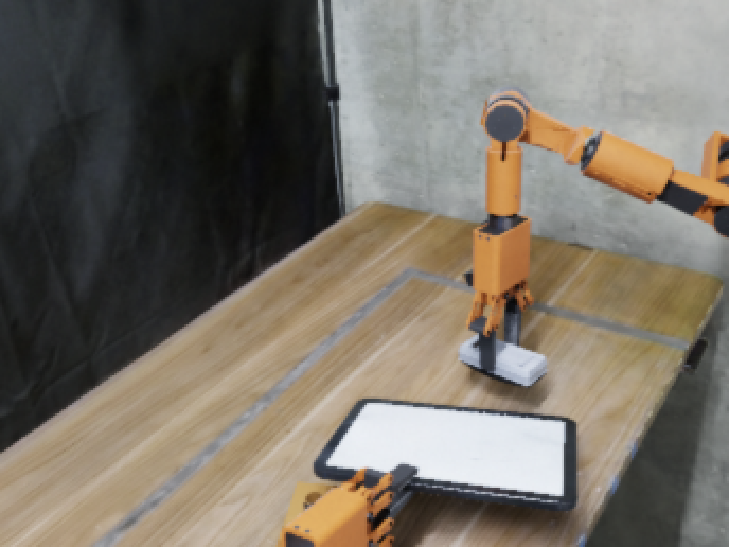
What is the distance between the camera and the small whiteboard at 539,461? Tell me briefly.
Answer:
Maybe 0.86 m.
What is the distance between the camera and the grey whiteboard eraser at 507,359? Tell me briefly.
Answer:
Maybe 1.03 m.
What is the distance between the camera and point 609,266? Tell me briefly.
Answer:
Maybe 1.36 m.
What is the distance between the camera and point 577,75? Tell me briefly.
Answer:
Maybe 1.29 m.
What is the distance between the camera and point 111,270? Tell me briefly.
Answer:
Maybe 1.17 m.
